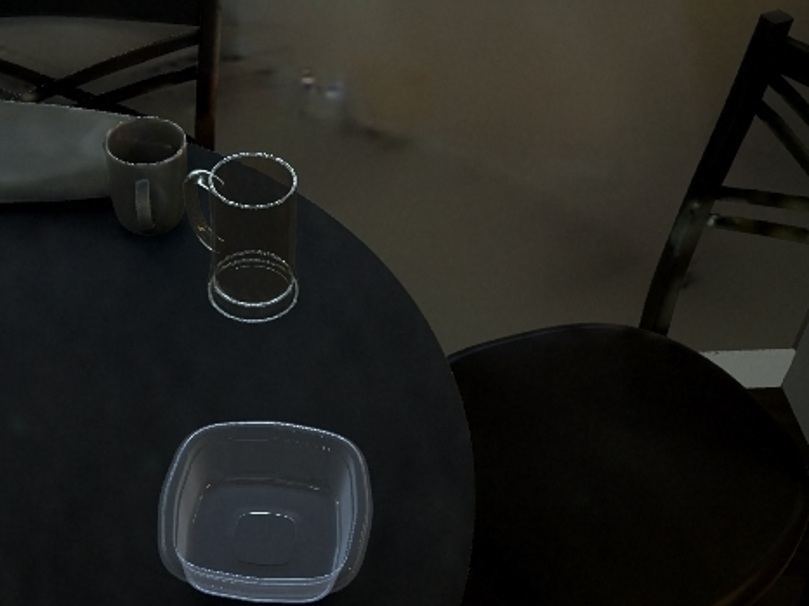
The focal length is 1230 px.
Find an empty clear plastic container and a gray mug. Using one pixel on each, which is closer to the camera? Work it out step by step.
Empty clear plastic container: pixel (226, 521), depth ~ 110.0 cm
Gray mug: pixel (150, 183), depth ~ 131.8 cm
Depths: 110.0 < 131.8
Answer: empty clear plastic container
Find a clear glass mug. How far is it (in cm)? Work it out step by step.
Pixel: (240, 190)
Edge pixels: (239, 154), (241, 320)
Apparent span = sqrt((241 - 239)**2 + (320 - 154)**2) = 166 px
Physical span ~ 17.2 cm
Depth = focal length * physical span / apparent span = 1230 * 17.2 / 166 = 127.4 cm
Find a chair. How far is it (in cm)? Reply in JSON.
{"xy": [703, 507], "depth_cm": 147.3}
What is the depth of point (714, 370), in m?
1.658
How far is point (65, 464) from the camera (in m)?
1.144
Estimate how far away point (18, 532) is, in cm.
108.8
